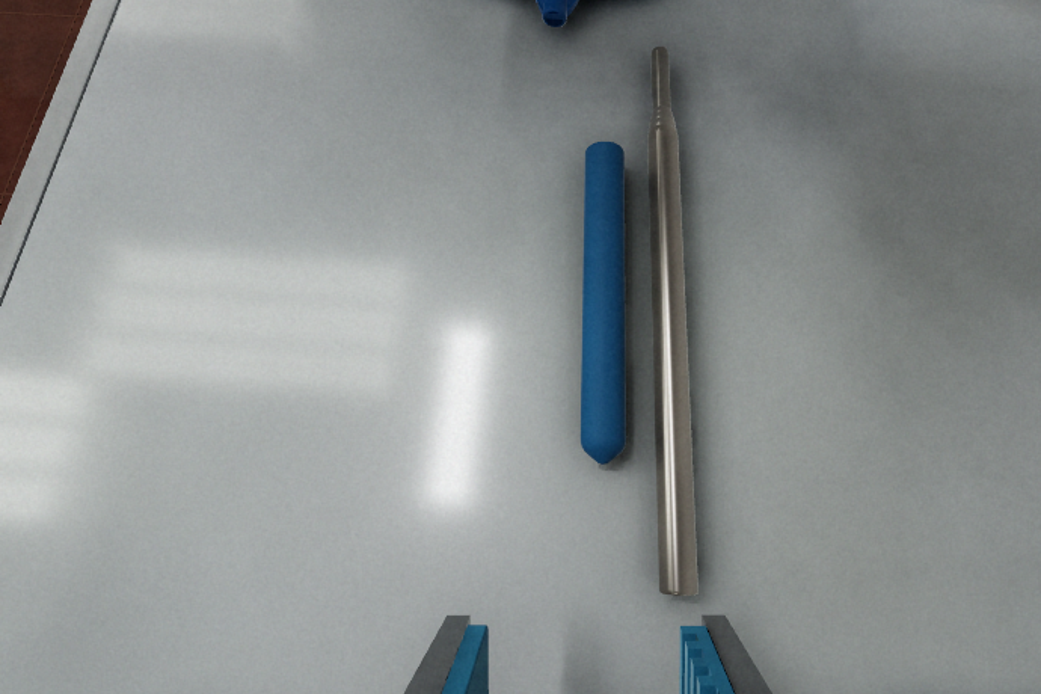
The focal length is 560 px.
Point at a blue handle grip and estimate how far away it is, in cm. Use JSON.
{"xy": [602, 192], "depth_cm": 16.3}
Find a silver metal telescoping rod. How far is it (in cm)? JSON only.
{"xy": [684, 560], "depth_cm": 13.7}
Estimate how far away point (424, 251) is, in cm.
17.2
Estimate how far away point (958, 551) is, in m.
0.147
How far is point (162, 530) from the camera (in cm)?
14.9
